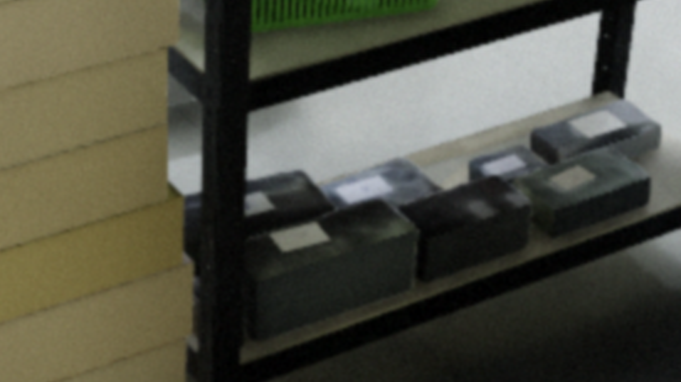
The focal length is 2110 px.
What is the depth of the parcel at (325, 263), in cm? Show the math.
Actual size ≈ 13.1 cm
Edge pixels: (311, 219), (342, 314)
Apparent size = sqrt((342 - 311)^2 + (314 - 219)^2) = 100 px
Distance = focal length * actual size / apparent size = 2110 * 13.1 / 100 = 276.4 cm
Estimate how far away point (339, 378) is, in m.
2.91
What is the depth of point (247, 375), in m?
2.71
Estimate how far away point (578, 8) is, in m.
2.78
